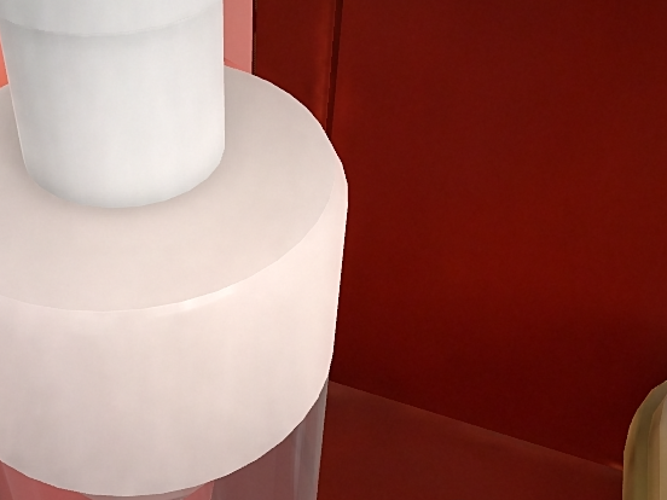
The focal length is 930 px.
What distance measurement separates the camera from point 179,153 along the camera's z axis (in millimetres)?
81

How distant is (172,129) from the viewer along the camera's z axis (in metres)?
0.079

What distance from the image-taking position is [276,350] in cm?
8.6

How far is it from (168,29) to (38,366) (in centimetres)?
3.0

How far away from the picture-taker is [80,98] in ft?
0.245

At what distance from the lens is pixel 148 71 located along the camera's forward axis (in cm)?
7.4

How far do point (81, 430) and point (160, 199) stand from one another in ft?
0.073

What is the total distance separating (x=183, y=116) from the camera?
0.079m

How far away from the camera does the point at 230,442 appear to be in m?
0.089

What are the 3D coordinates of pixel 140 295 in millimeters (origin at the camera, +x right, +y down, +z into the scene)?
(-16, 4, 76)

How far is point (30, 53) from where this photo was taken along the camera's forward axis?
73 mm

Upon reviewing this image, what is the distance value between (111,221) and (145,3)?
0.067 ft

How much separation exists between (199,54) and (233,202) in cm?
1.4

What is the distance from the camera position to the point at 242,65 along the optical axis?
0.635 ft

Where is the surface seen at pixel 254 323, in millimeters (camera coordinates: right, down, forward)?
(-7, 6, 81)

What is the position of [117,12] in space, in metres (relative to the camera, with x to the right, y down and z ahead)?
(-0.016, -0.018, 0.068)

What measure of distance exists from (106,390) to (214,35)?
0.032 metres
